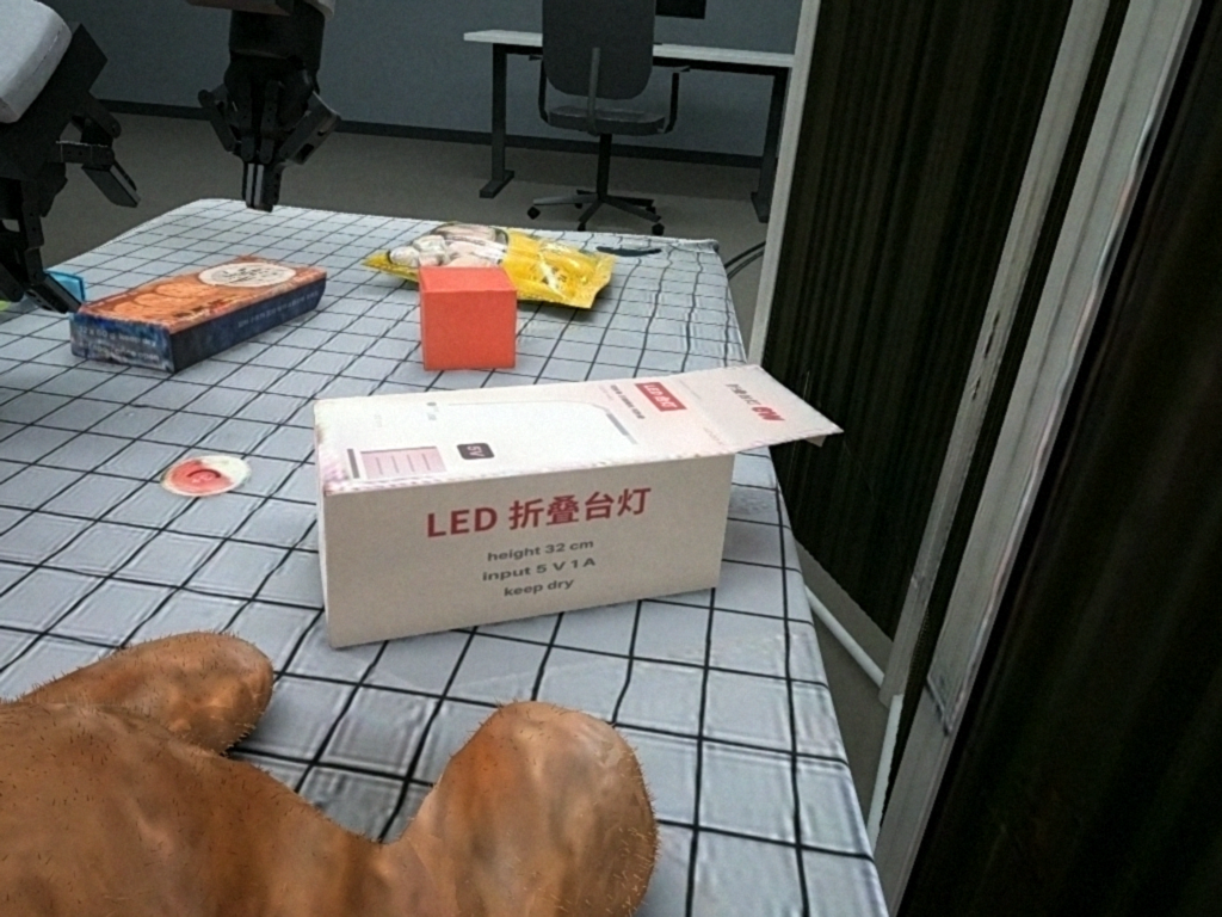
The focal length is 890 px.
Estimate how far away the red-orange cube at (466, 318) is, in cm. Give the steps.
Physical size ≈ 7.6 cm
Opposite edges: (420, 318), (516, 318)
Apparent size = 516 - 420 = 96 px
Distance from the camera = focal length × physical size / apparent size = 890 × 7.6 / 96 = 70.5 cm
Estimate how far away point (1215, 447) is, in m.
0.541
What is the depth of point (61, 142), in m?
0.561
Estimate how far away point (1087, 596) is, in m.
0.625
